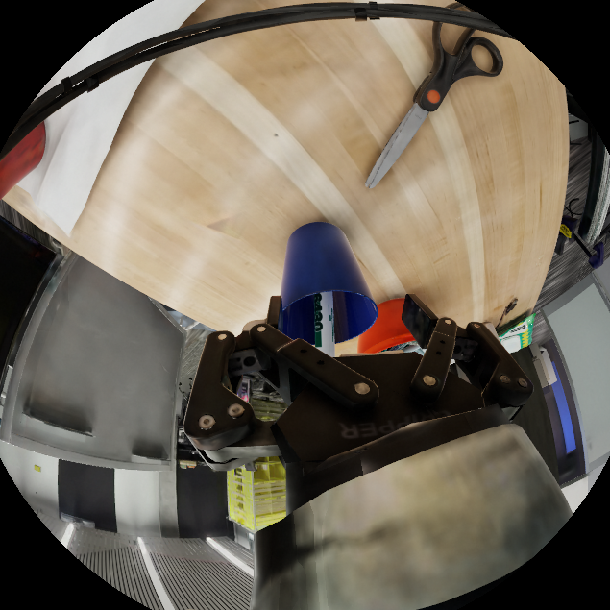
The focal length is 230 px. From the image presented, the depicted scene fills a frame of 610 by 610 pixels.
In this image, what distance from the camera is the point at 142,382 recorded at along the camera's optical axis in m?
1.151

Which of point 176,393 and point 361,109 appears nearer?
point 361,109

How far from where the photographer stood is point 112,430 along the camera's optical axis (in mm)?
798

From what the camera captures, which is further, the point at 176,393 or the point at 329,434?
the point at 176,393

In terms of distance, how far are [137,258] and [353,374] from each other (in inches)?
10.88

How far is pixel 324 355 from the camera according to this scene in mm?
86

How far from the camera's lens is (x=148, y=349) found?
50.19 inches

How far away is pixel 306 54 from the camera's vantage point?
0.093 m

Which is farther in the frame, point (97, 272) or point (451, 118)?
point (97, 272)

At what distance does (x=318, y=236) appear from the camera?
0.641ft

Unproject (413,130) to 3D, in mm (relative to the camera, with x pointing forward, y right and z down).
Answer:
(133, 84, -136)

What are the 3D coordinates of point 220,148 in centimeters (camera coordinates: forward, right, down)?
(14.8, -6.7, -12.4)

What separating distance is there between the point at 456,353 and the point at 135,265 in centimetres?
33.0

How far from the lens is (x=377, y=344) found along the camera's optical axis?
28.4 centimetres

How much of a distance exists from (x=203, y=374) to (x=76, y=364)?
119.4 cm

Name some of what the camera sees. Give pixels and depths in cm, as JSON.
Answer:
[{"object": "green packet", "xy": [520, 332], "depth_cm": 44.3}, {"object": "black scissors", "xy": [439, 77], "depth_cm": 8.9}]

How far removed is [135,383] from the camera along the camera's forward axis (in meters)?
1.087

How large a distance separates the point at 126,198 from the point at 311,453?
0.252m
